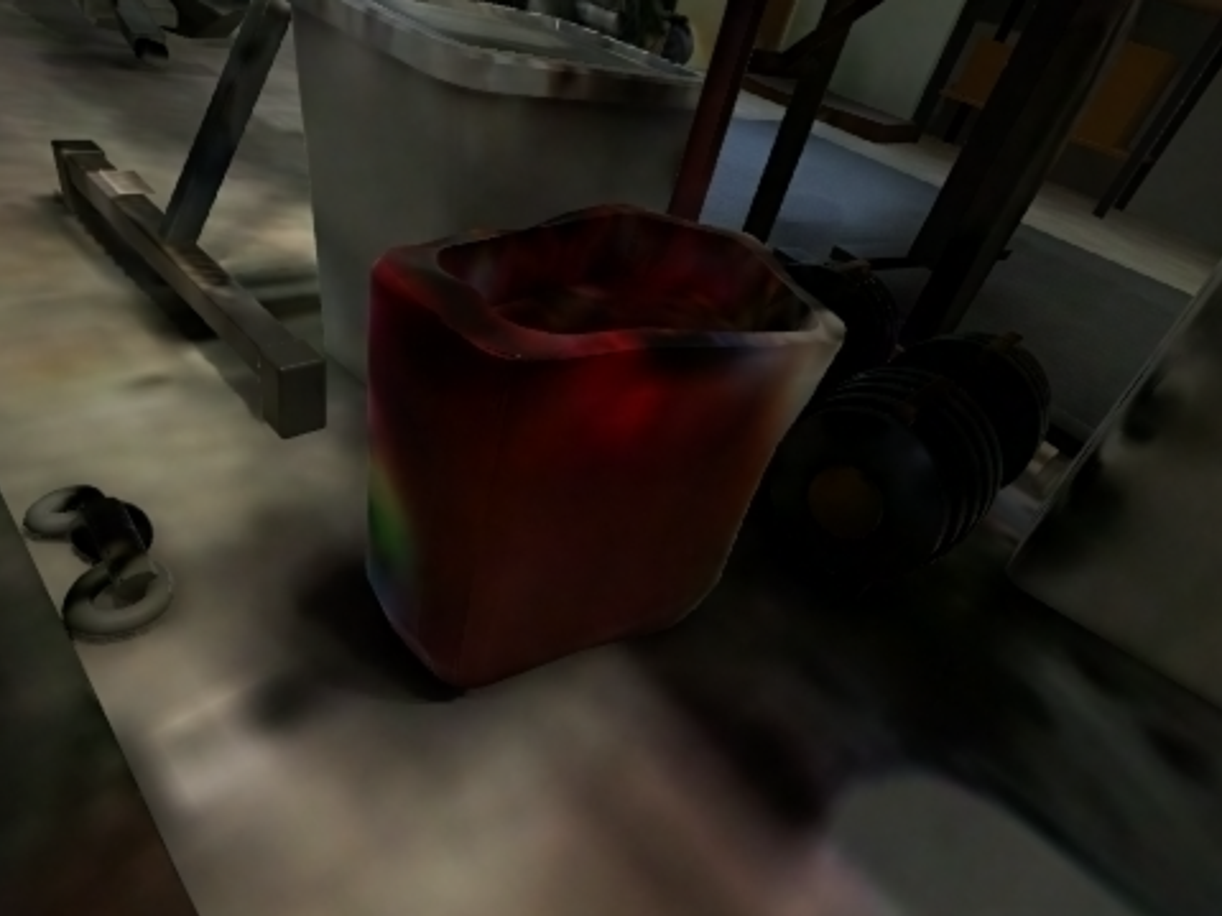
Question: Find the true width of the dumbbell seen at (922, 424).
Options: 27.1 centimeters | 18.7 centimeters
Answer: 18.7 centimeters

Question: Edge to edge, how wide is the red container?
Options: 27.8 centimeters | 53.4 centimeters
Answer: 27.8 centimeters

Question: Give me the depth of the red container.
Options: 40.7 centimeters | 21.6 centimeters
Answer: 40.7 centimeters

Question: Could you work out the distance between the red container seen at (621, 437) and the dumbbell seen at (922, 424)?
Options: 34.7 centimeters | 72.6 centimeters | 16.6 centimeters | 7.9 centimeters
Answer: 34.7 centimeters

